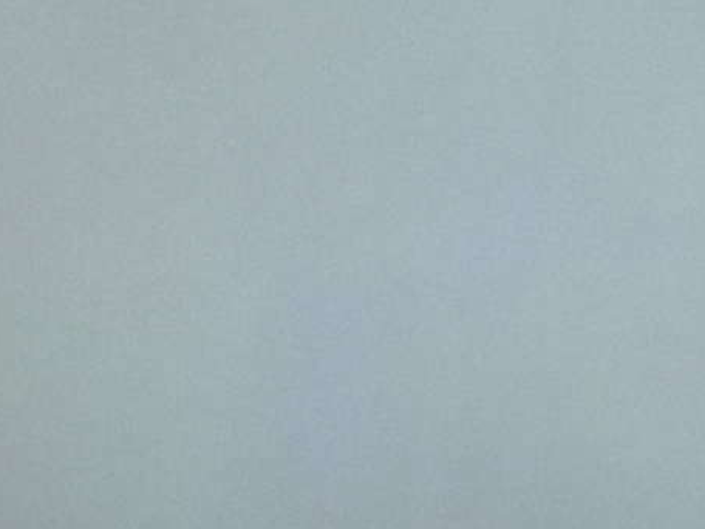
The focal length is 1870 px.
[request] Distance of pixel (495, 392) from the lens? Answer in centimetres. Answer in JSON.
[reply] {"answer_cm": 37.1}
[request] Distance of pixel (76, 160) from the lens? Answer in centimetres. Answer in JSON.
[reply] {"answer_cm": 35.2}
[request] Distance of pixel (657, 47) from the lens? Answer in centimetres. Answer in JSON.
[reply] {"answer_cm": 42.4}
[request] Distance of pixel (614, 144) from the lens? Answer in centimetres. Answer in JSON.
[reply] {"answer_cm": 40.8}
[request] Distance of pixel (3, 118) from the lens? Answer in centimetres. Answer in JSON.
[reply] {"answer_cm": 34.9}
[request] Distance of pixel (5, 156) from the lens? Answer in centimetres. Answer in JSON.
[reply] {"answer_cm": 34.6}
